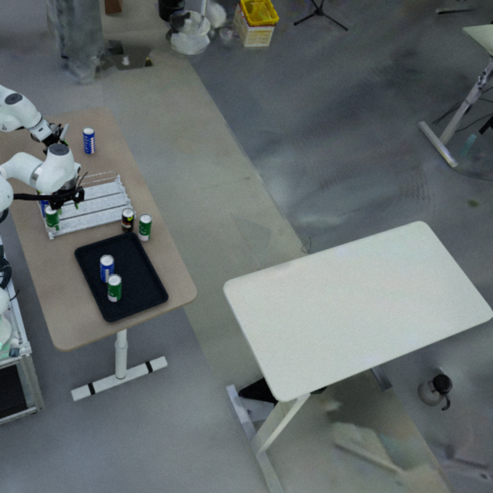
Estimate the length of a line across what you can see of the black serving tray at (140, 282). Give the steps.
True size: about 27.3 cm
Edges: (90, 289), (150, 261)
Size in the image = sqrt((150 - 90)^2 + (289 - 261)^2) = 66 px
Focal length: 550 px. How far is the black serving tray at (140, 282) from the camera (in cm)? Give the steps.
Depth = focal length * true size / size in the image = 550 * 27.3 / 66 = 227.5 cm
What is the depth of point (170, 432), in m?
2.834
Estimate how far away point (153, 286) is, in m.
2.277
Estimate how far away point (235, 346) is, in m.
3.184
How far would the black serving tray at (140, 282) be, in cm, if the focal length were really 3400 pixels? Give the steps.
Depth = focal length * true size / size in the image = 3400 * 27.3 / 66 = 1406.4 cm
